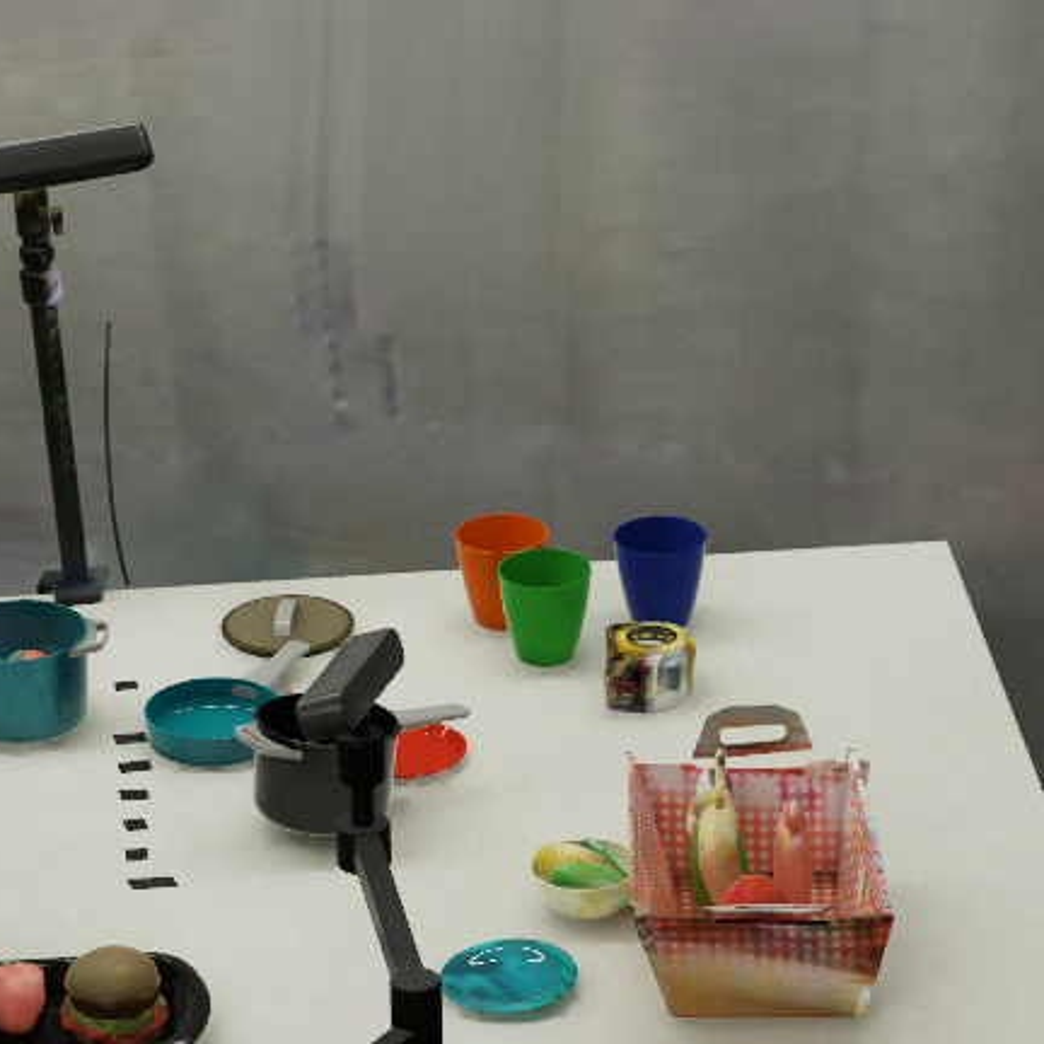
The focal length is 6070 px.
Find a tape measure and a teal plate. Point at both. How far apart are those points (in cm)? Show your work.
Tape measure: at (651, 653), depth ≈ 492.3 cm
Teal plate: at (482, 967), depth ≈ 455.6 cm
Gap across the image ≈ 27.8 cm
Depth gap = 492.3 − 455.6 = 36.7 cm
Straight-line distance = √(gap across the image² + depth gap²) = √(27.8² + 36.7²) = 46.0 cm
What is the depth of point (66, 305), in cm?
538.4
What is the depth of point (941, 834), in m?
4.720
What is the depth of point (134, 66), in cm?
529.3
